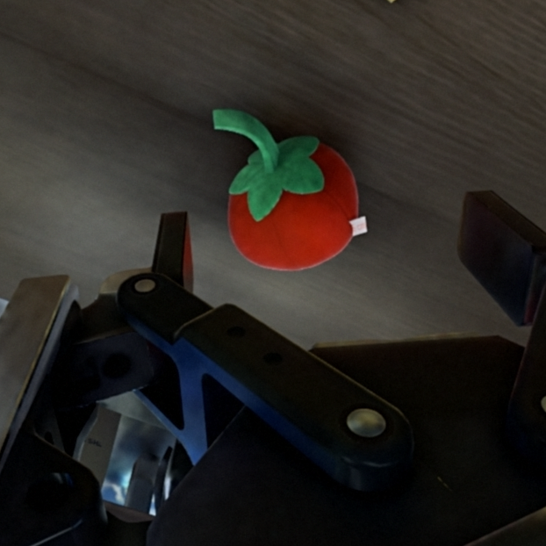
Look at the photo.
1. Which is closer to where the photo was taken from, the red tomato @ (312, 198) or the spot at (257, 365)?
spot at (257, 365)
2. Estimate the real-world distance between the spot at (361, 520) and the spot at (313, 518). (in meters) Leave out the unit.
0.006
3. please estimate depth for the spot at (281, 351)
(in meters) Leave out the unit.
0.089
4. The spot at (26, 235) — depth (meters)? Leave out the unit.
0.272
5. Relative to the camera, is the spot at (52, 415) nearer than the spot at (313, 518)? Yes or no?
No
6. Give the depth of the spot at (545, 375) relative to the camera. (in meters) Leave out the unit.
0.083
